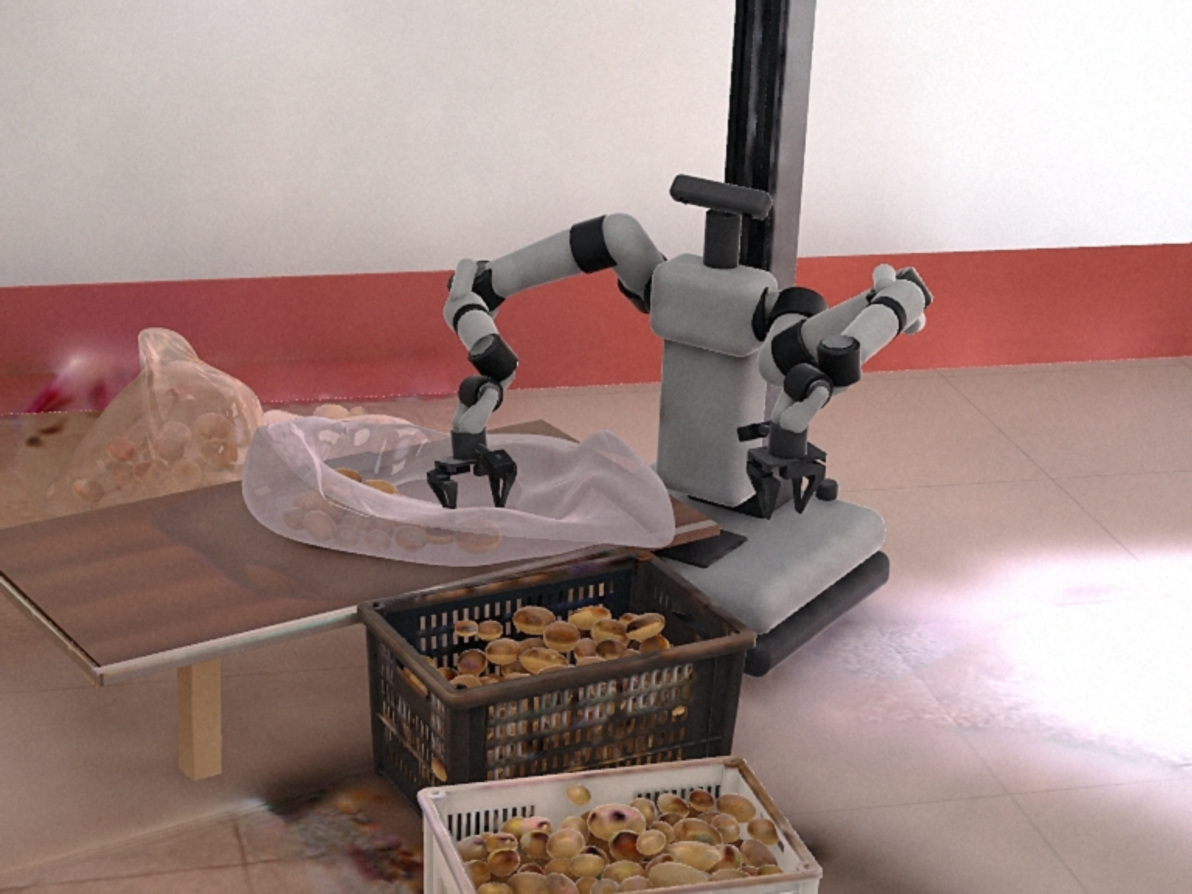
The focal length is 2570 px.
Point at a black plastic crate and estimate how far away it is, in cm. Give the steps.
Pixel: (627, 571)
Endpoints: (371, 714), (755, 645)
Size in pixels = √((755 - 371)² + (714 - 645)²) = 390 px
True size ≈ 60.1 cm
Distance from the camera = focal length · true size / size in pixels = 2570 · 60.1 / 390 = 396.0 cm
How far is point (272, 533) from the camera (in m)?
4.186
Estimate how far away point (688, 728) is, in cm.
389.8
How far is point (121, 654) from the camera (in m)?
3.763
